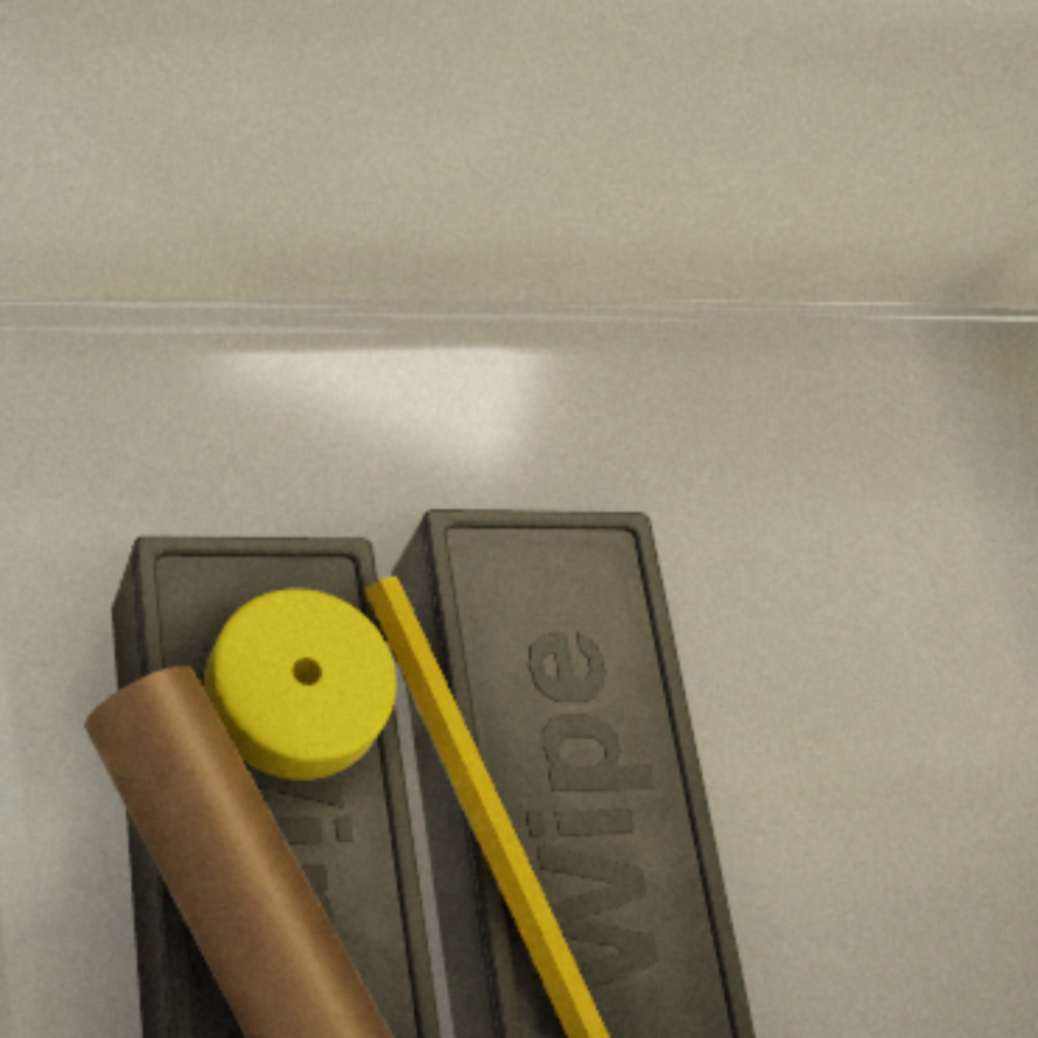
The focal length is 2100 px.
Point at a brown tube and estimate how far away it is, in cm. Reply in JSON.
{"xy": [188, 781], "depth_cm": 35.0}
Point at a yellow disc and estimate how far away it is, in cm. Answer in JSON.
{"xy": [286, 689], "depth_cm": 37.4}
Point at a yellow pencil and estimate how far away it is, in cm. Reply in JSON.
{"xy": [485, 804], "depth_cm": 38.0}
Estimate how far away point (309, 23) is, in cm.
40.1
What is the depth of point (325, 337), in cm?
46.2
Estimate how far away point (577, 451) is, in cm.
46.6
